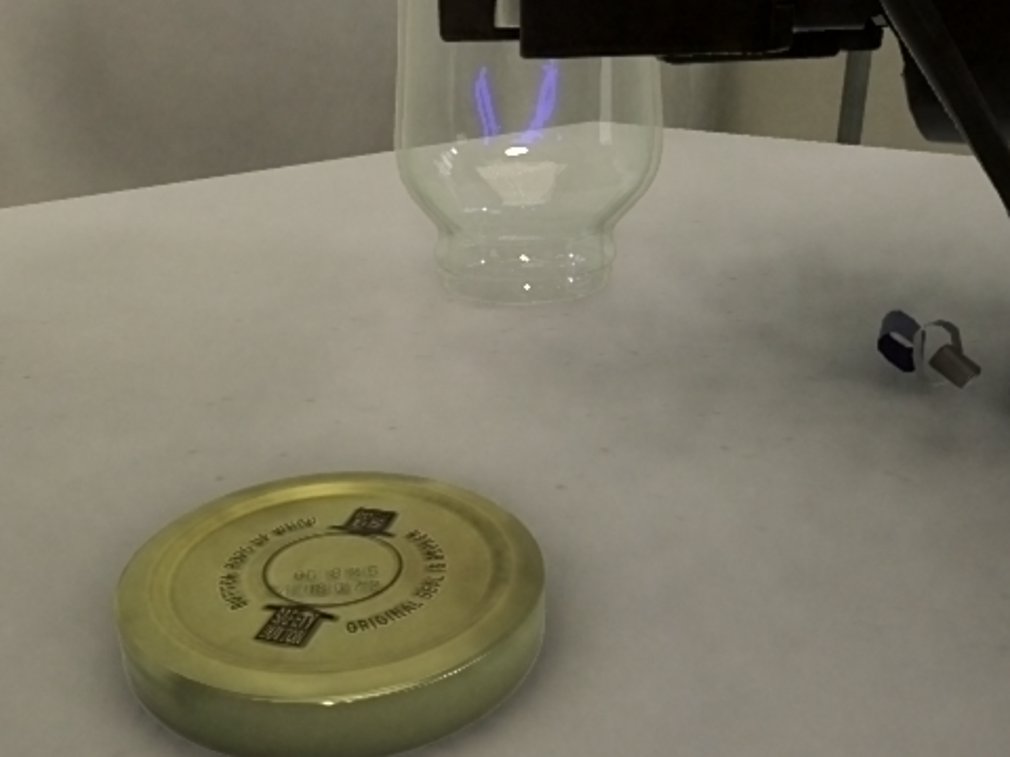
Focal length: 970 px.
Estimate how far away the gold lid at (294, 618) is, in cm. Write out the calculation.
Real span ≈ 6.1 cm
Edge pixels: (113, 618), (544, 618)
Span in pixels = 544 - 113 = 431 px
Distance from the camera = focal length × real span / span in pixels = 970 × 6.1 / 431 = 13.7 cm
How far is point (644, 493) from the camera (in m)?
0.19
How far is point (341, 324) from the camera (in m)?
0.30
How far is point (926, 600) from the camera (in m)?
0.15
